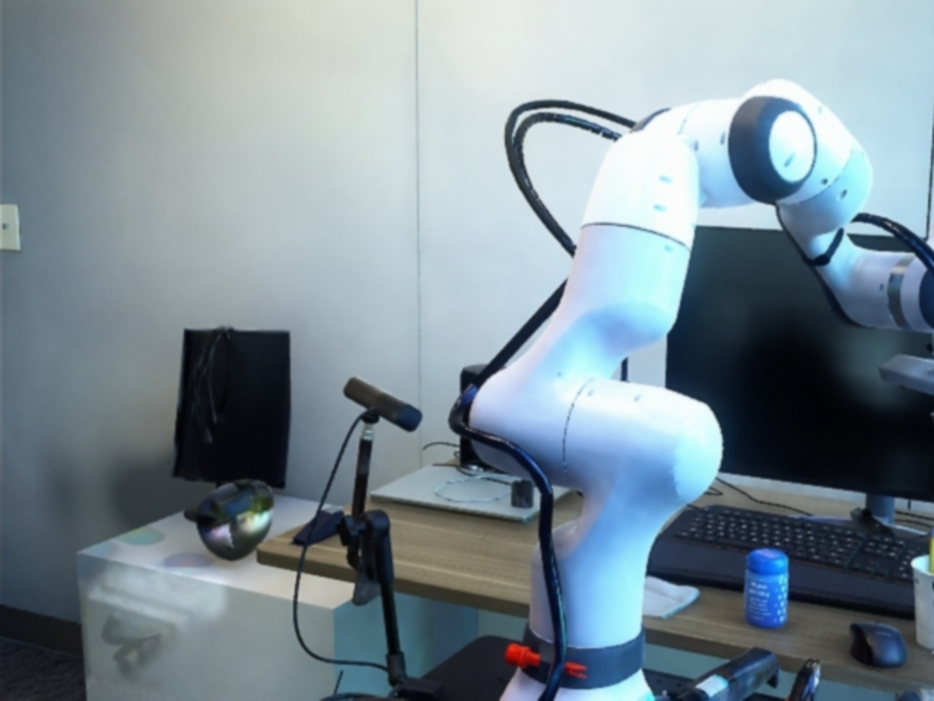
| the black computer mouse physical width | 0.07 m |
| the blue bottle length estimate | 0.11 m |
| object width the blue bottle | 0.06 m |
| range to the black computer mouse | 1.71 m |
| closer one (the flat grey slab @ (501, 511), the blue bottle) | the blue bottle |
